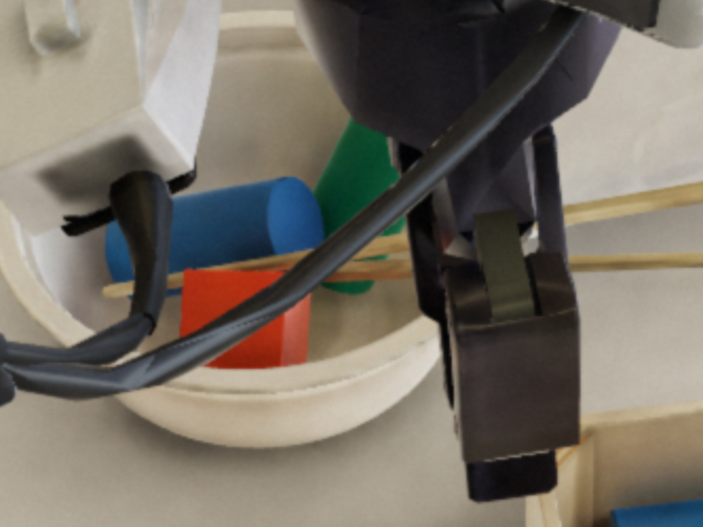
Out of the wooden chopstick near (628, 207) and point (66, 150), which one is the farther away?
wooden chopstick near (628, 207)
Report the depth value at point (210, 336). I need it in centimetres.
59
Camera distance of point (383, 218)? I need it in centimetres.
61
